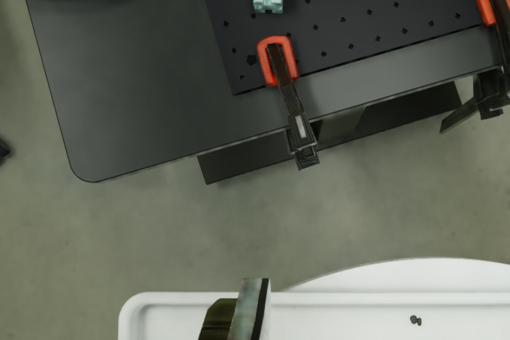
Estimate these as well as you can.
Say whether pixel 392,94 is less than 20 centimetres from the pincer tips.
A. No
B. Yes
A.
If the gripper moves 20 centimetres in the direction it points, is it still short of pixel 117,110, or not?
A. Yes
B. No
A.
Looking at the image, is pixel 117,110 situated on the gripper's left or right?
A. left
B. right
A.
